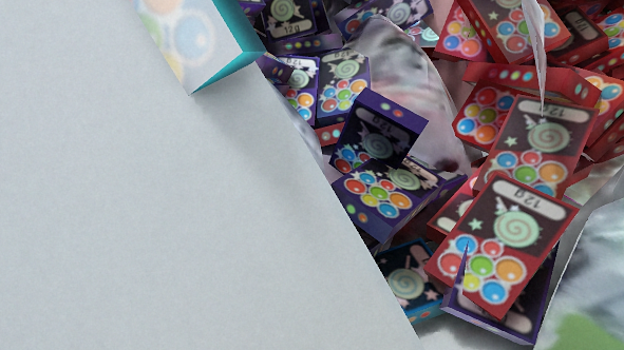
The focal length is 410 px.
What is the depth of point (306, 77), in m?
0.377
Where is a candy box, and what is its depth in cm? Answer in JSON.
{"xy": [207, 12], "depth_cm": 10.1}
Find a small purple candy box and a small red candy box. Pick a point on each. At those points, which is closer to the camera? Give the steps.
Small purple candy box: pixel (391, 195), depth ≈ 26.3 cm
Small red candy box: pixel (504, 267), depth ≈ 22.9 cm
Comparison: 22.9 < 26.3
Closer to the camera: small red candy box
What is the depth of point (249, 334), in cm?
10.6
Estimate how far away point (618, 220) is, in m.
0.245
